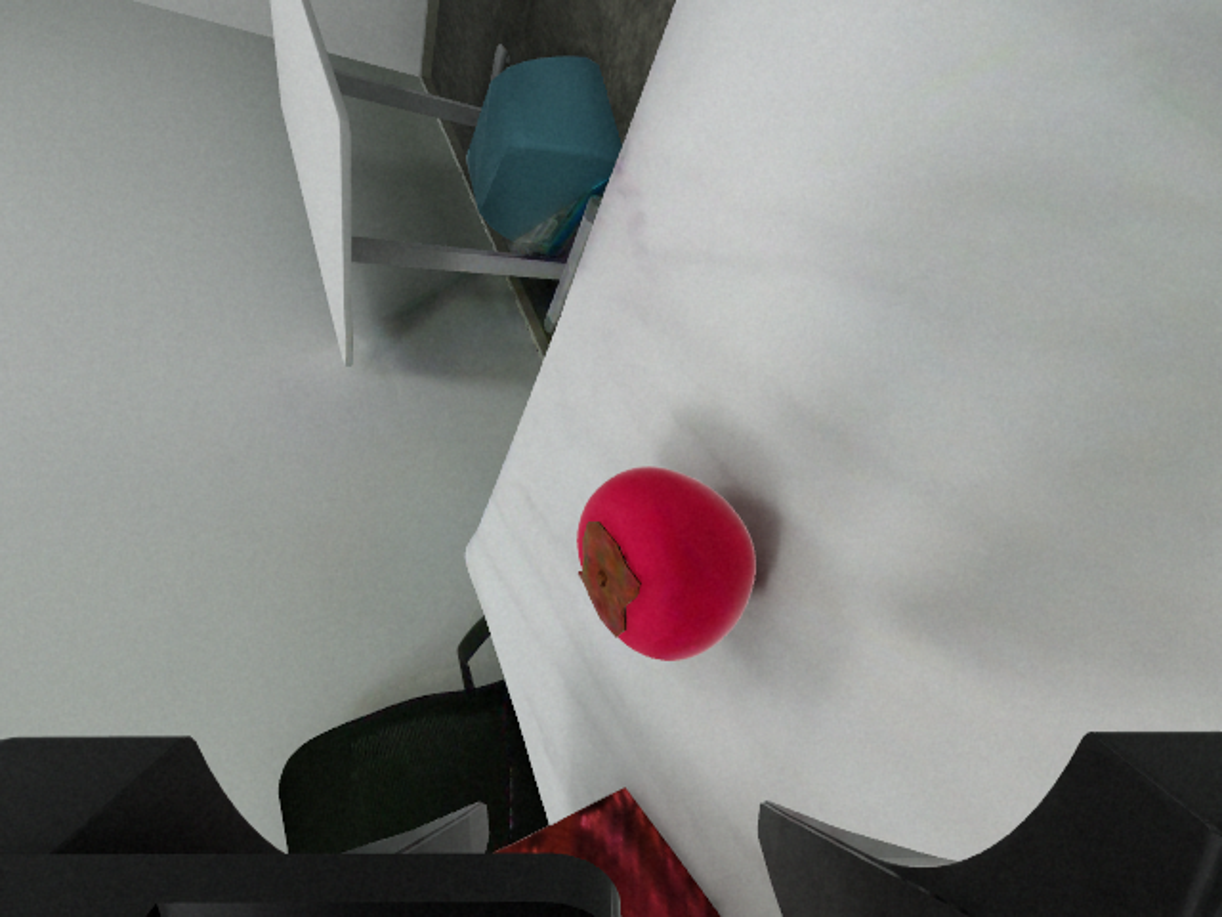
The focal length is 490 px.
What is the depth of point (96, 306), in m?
1.305
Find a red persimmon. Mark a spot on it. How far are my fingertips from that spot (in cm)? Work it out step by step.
Where the fingertips would meet: at (622, 816), depth ≈ 13.4 cm
Red persimmon: at (657, 572), depth ≈ 17.9 cm
Forward = object depth - fingertip depth = 17.9 - 13.4 = 4.5 cm
Right of the fingertips ≈ 1.4 cm
Down from the fingertips ≈ -5.7 cm
Total distance = √(forward² + right² + down²) = √(4.5² + 1.4² + (-5.7)²) = 7.4 cm
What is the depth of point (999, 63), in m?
0.124
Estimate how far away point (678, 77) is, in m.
0.213
